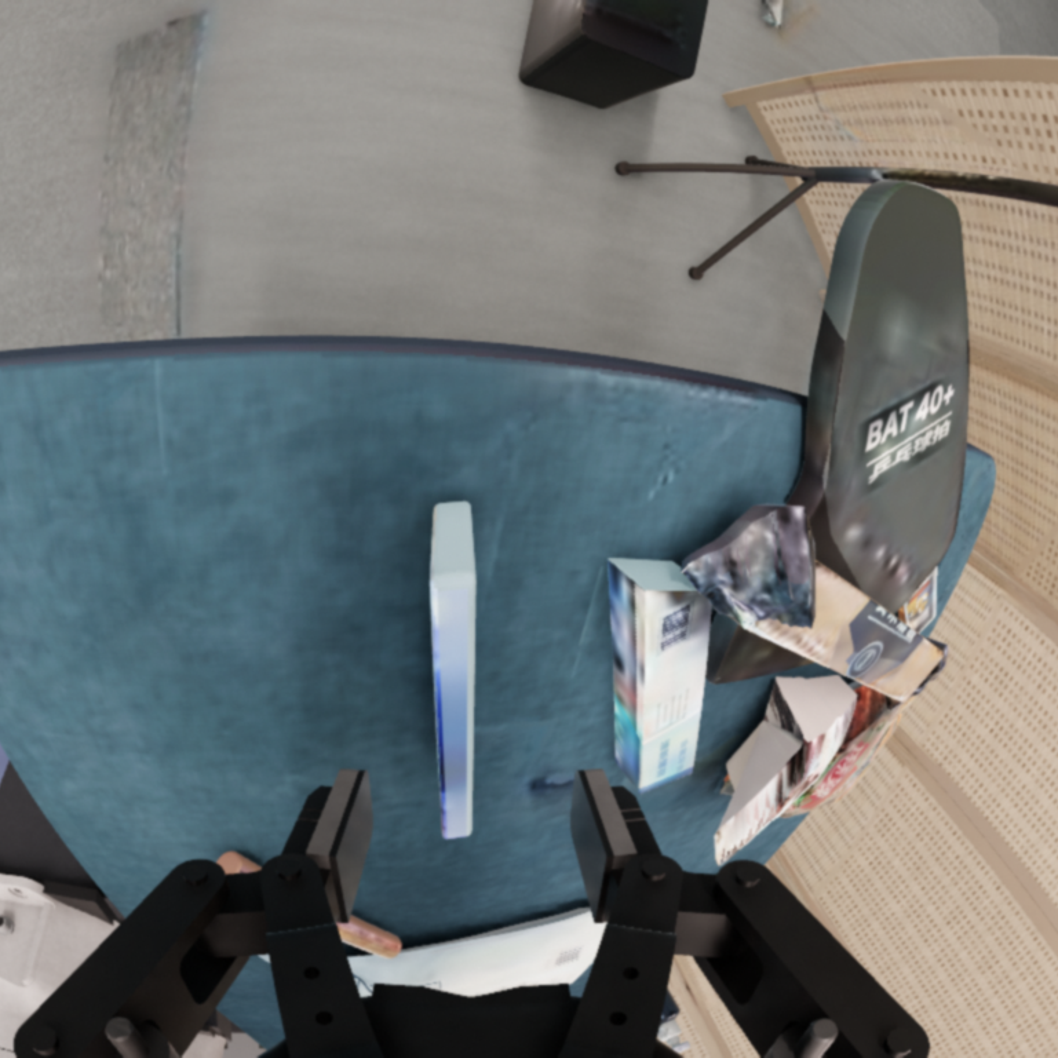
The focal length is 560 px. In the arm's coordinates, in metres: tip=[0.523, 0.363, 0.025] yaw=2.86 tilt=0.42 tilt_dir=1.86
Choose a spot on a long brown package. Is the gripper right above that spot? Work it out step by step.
Long brown package: pixel (790, 587)
Where the gripper would land: (410, 584)
Offset right in the picture ≈ 0.140 m
Offset up in the picture ≈ 0.014 m
Picture right, in the arm's axes = (cos(yaw), sin(yaw)) = (cos(2.86), sin(2.86)) = (-0.961, 0.278)
Picture up, in the arm's axes = (-sin(yaw), cos(yaw)) = (-0.278, -0.961)
Move = offset right × picture right + offset up × picture up = 0.140 × (-0.961, 0.278) + 0.014 × (-0.278, -0.961) = (-0.138, 0.025) m
Goal = tip + move = (0.523, 0.363) + (-0.138, 0.025) = (0.385, 0.388) m
Distance to move = √((-0.138)² + 0.025²) = 0.140 m
Lined up (within 0.02 m)? 0.140 ≥ 0.02, so no
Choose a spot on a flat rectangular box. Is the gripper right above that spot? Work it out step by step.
Flat rectangular box: pixel (449, 557)
Where the gripper would land: (410, 584)
Offset right in the picture ≈ 0.008 m
Offset up in the picture ≈ 0.037 m
Picture right, in the arm's axes = (cos(yaw), sin(yaw)) = (cos(2.86), sin(2.86)) = (-0.961, 0.278)
Picture up, in the arm's axes = (-sin(yaw), cos(yaw)) = (-0.278, -0.961)
Move = offset right × picture right + offset up × picture up = 0.008 × (-0.961, 0.278) + 0.037 × (-0.278, -0.961) = (-0.018, -0.033) m
Goal = tip + move = (0.523, 0.363) + (-0.018, -0.033) = (0.505, 0.330) m
Distance to move = √((-0.018)² + (-0.033)²) = 0.038 m
Lined up (within 0.02 m)? 0.038 ≥ 0.02, so no
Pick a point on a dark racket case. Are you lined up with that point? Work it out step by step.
Dark racket case: pixel (872, 459)
Where the gripper would land: (410, 584)
Offset right in the picture ≈ 0.229 m
Offset up in the picture ≈ 0.047 m
Picture right, in the arm's axes = (cos(yaw), sin(yaw)) = (cos(2.86), sin(2.86)) = (-0.961, 0.278)
Picture up, in the arm's axes = (-sin(yaw), cos(yaw)) = (-0.278, -0.961)
Move = offset right × picture right + offset up × picture up = 0.229 × (-0.961, 0.278) + 0.047 × (-0.278, -0.961) = (-0.233, 0.018) m
Goal = tip + move = (0.523, 0.363) + (-0.233, 0.018) = (0.290, 0.381) m
Distance to move = √((-0.233)² + 0.018²) = 0.234 m
Lined up (within 0.02 m)? 0.234 ≥ 0.02, so no
